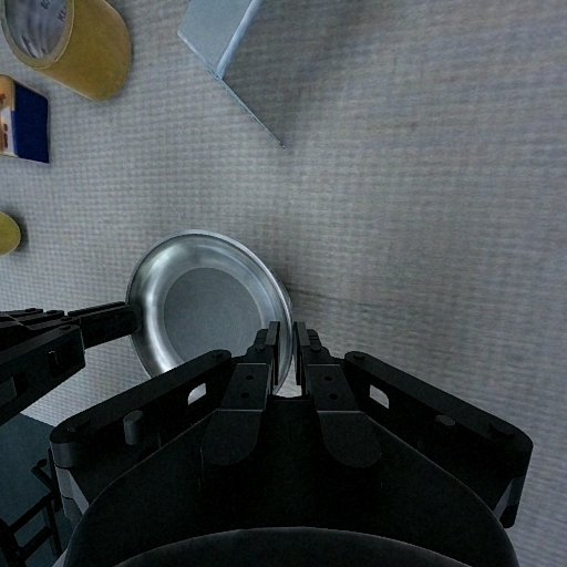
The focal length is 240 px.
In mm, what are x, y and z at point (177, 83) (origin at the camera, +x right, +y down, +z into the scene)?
(-110, -208, 248)

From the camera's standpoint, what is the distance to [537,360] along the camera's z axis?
0.204 m

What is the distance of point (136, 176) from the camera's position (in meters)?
0.282

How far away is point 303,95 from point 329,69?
0.092ft

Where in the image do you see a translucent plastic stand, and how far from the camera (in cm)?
(218, 39), 13.1 cm

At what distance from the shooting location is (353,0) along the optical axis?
0.194 m

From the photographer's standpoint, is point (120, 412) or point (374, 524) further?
point (120, 412)

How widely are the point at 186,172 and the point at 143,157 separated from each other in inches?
2.37

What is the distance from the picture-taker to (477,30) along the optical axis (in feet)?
0.580

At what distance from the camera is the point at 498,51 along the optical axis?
0.577 ft

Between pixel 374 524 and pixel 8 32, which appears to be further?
pixel 8 32

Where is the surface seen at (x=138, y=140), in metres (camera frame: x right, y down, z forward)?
(-0.165, -0.164, 0.273)

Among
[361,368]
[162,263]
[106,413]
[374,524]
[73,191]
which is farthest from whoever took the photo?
[73,191]

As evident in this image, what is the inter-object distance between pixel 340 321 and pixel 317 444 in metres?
0.192

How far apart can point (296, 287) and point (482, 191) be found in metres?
0.178

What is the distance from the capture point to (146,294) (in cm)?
19.0

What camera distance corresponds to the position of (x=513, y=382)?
0.697ft

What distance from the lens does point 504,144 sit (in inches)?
7.26
